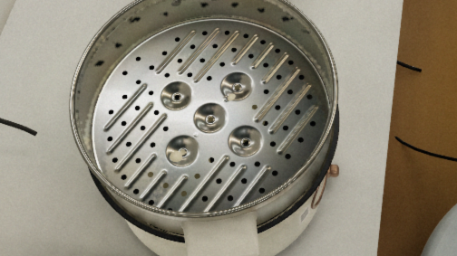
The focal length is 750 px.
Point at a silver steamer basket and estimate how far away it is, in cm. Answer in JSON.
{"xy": [213, 229], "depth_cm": 75.6}
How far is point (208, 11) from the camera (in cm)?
94.5
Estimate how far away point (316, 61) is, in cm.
89.3
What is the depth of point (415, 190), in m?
1.74
